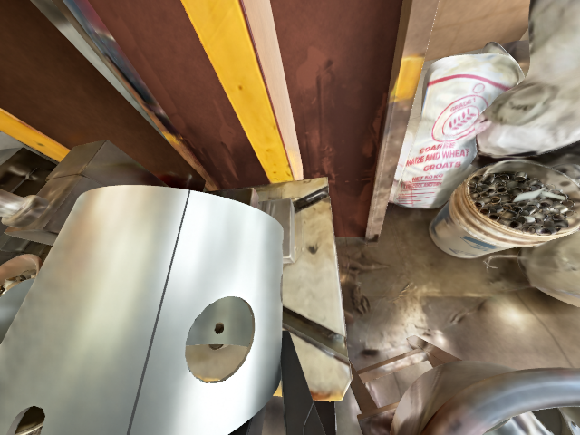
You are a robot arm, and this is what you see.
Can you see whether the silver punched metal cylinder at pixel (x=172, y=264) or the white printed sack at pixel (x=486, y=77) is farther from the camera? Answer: white printed sack
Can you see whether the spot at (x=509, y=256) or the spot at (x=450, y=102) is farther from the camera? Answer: spot at (x=509, y=256)
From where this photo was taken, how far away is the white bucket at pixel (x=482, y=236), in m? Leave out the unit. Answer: 0.619
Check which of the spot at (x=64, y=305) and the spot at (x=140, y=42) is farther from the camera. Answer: spot at (x=140, y=42)
